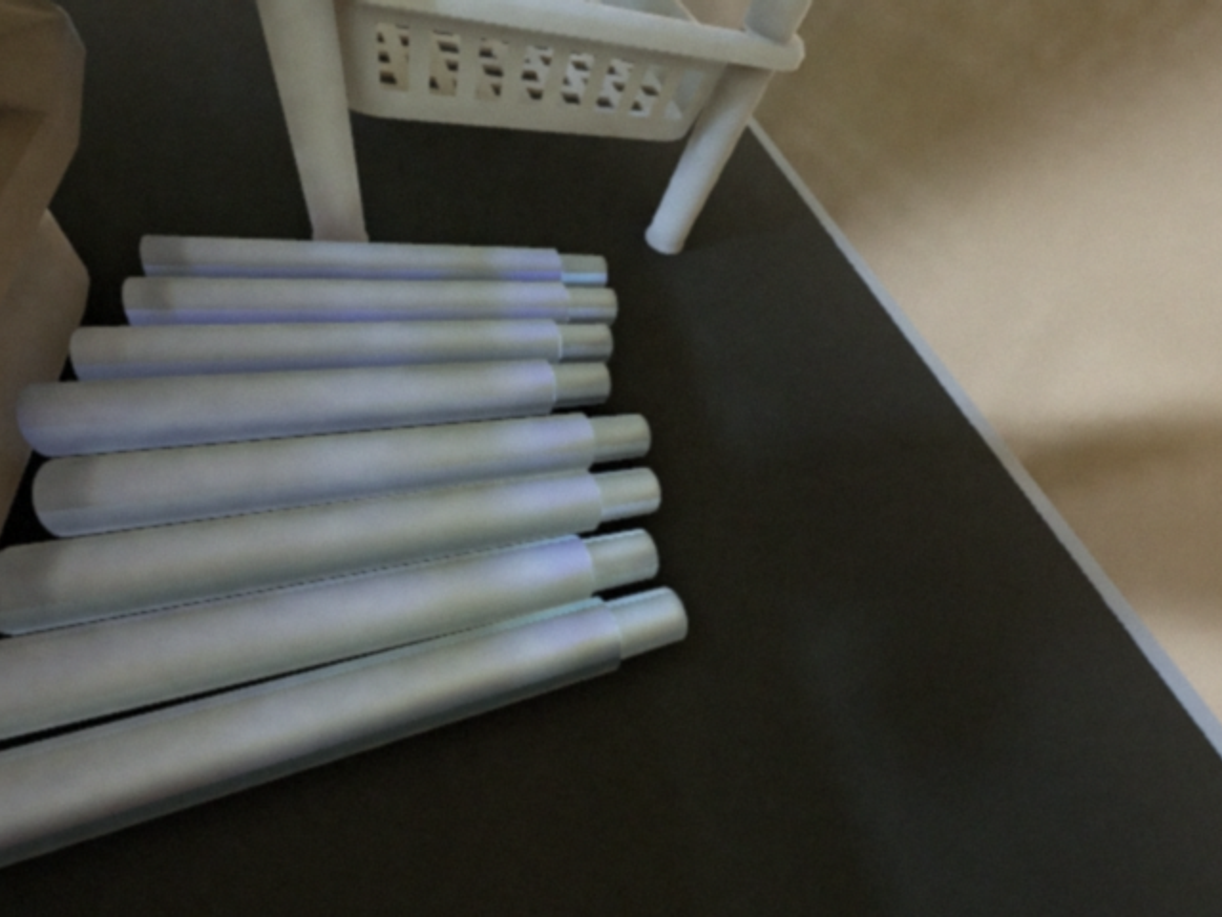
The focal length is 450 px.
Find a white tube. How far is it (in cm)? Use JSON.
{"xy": [6, 816], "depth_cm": 7.1}
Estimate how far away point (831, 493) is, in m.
0.17
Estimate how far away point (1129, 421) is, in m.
0.18
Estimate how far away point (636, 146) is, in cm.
25.8
